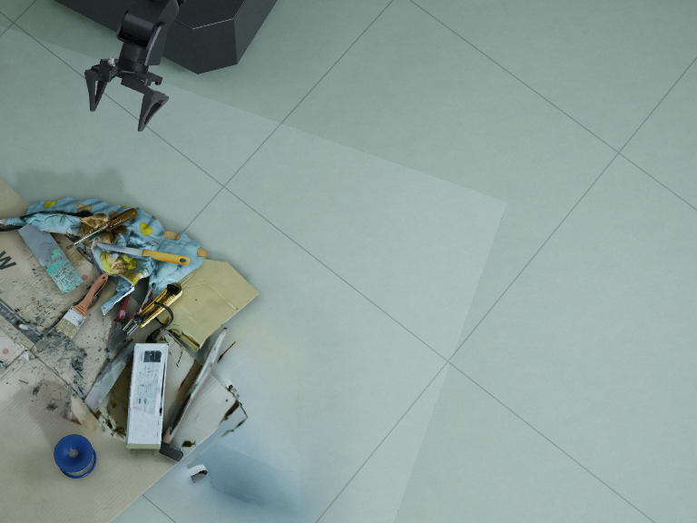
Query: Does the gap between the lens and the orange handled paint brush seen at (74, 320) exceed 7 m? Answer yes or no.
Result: No
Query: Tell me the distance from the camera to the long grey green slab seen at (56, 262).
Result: About 3.25 m
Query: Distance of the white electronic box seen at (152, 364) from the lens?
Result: About 3.17 m
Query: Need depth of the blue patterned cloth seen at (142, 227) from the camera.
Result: About 3.28 m
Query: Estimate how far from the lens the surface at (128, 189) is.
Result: About 3.34 m
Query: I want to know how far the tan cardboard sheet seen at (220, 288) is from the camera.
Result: About 3.25 m
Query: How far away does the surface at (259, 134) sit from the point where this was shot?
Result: About 3.39 m
